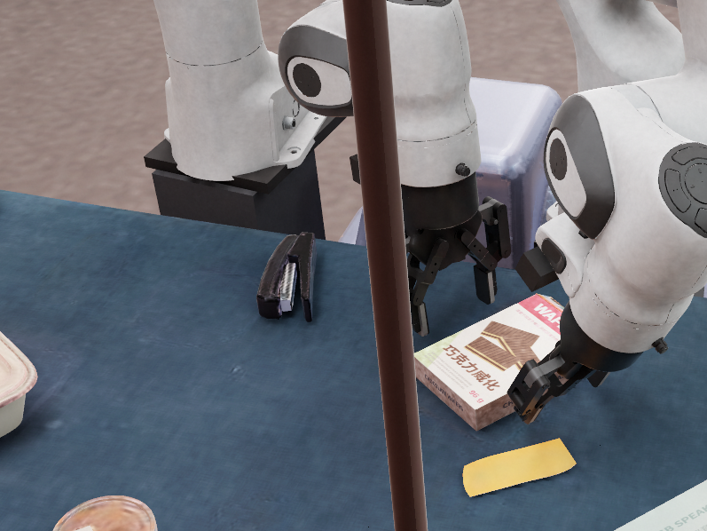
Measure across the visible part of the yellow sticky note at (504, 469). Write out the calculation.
Real span ≈ 9.9 cm
Endpoints: (463, 480), (569, 453)
Span in the image = √((569 − 463)² + (480 − 453)²) = 109 px
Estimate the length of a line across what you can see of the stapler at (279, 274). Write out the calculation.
Real span ≈ 5.3 cm
Endpoints: (262, 273), (313, 277)
Span in the image = √((313 − 262)² + (277 − 273)²) = 51 px
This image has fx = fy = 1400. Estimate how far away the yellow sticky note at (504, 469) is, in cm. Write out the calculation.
Distance from the camera = focal length × real span / span in the image = 1400 × 9.9 / 109 = 127.2 cm
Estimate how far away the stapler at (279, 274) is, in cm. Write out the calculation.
Distance from the camera = focal length × real span / span in the image = 1400 × 5.3 / 51 = 145.5 cm
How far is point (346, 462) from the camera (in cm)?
125.0
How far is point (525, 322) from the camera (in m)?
1.355
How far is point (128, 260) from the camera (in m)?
1.513
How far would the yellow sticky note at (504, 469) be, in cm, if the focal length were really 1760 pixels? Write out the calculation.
Distance from the camera = focal length × real span / span in the image = 1760 × 9.9 / 109 = 159.9 cm
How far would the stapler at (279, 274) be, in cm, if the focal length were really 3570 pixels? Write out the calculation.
Distance from the camera = focal length × real span / span in the image = 3570 × 5.3 / 51 = 371.0 cm
